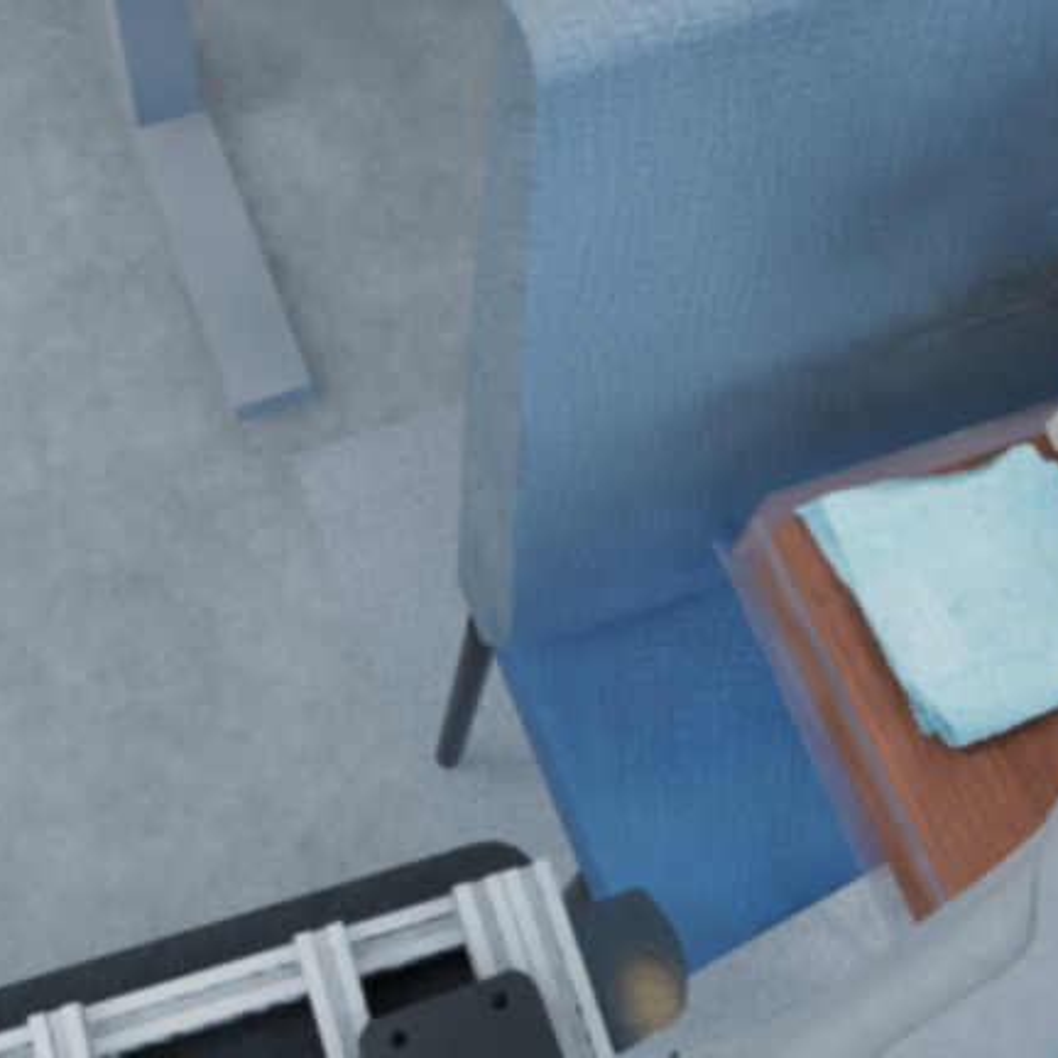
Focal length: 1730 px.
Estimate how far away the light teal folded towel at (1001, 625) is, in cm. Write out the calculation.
Actual span ≈ 10.9 cm
Edges: (921, 477), (1048, 712)
Apparent span = √((1048 − 921)² + (712 − 477)²) = 267 px
Distance from the camera = focal length × actual span / apparent span = 1730 × 10.9 / 267 = 70.6 cm
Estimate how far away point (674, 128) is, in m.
0.612
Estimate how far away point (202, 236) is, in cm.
152.2
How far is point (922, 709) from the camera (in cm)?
70.6
